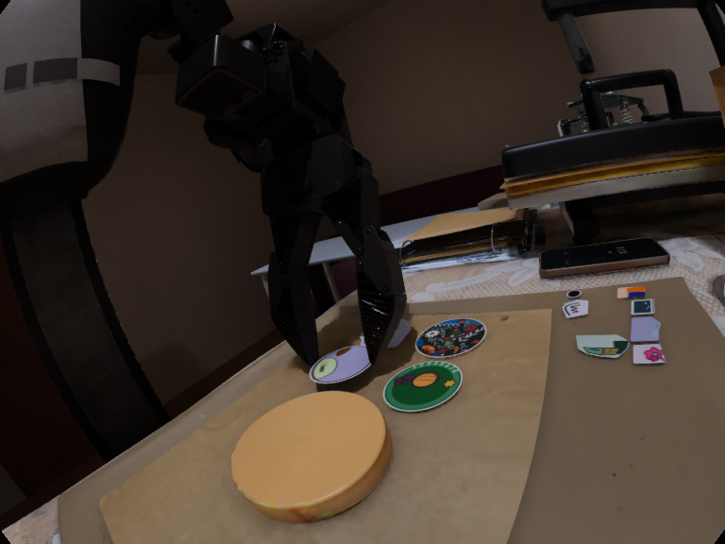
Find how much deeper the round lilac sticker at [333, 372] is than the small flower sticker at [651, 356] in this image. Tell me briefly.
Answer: 0.095 m behind.
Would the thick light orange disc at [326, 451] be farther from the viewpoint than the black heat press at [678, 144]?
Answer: No
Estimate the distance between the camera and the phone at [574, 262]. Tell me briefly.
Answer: Somewhere near 0.279 m.
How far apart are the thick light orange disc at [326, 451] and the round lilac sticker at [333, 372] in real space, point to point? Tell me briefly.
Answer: They're about 0.084 m apart.
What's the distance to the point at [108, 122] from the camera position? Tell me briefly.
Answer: 0.195 m or so.
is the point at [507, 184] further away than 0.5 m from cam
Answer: No
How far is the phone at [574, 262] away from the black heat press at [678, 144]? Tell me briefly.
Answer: Best guess: 0.200 m.
